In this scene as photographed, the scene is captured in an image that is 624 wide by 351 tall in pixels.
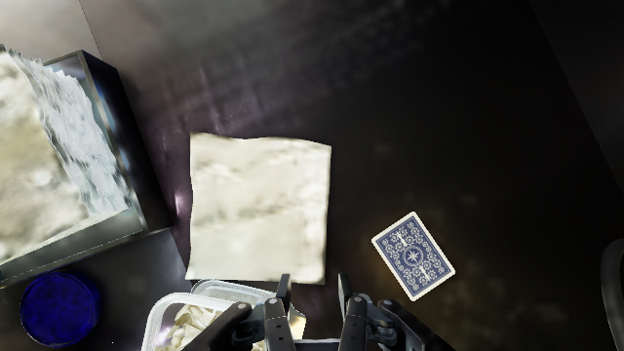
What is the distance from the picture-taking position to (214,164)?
28.7 centimetres

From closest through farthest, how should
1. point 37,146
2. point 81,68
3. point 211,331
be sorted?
point 211,331
point 37,146
point 81,68

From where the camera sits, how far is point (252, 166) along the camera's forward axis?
0.29 metres

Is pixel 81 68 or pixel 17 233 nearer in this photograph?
pixel 17 233

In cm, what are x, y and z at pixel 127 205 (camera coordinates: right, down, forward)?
(-20.5, 3.3, 26.0)

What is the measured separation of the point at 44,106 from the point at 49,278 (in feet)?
0.68

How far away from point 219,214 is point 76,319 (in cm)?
20.9

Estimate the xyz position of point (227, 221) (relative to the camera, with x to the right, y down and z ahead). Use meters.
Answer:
(-0.103, 0.057, 0.286)

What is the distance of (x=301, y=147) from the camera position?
11.19 inches

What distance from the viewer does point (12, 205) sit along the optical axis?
21.3cm

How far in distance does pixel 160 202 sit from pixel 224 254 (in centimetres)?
10.0

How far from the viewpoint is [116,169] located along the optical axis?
27.6 cm

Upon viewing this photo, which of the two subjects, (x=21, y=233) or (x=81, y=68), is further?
(x=81, y=68)

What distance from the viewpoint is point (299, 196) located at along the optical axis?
11.25 inches

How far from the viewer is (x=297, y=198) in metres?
0.29

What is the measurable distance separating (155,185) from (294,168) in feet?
0.56

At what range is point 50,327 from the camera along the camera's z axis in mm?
280
